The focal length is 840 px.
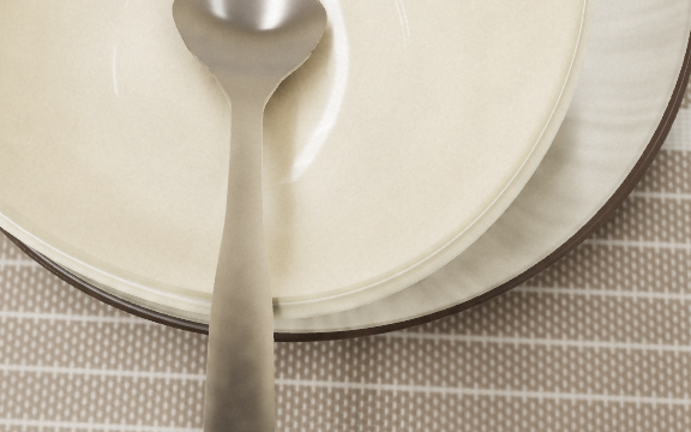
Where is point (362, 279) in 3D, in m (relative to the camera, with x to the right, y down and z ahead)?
(0.003, 0.010, 0.137)

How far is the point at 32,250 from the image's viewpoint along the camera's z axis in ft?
0.561

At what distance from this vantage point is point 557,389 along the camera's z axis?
0.670 feet

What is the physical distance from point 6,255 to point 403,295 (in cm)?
9.8

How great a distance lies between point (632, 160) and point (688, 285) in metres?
0.048

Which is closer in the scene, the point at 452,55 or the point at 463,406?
the point at 452,55

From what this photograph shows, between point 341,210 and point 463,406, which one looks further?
point 463,406

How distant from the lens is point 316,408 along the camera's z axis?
20.0 cm

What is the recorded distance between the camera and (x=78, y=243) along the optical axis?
5.51 inches

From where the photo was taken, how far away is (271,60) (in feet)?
0.601

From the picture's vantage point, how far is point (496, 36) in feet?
0.557

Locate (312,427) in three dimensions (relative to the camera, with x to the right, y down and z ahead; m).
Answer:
(-0.008, 0.050, 0.199)

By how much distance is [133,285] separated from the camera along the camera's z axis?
0.131 m

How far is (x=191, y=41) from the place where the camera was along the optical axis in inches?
7.08

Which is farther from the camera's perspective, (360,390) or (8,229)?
(360,390)

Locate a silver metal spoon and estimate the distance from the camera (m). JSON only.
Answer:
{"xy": [240, 43], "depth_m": 0.188}

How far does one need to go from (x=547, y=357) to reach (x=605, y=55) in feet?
0.241

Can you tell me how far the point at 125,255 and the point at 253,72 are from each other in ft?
0.169
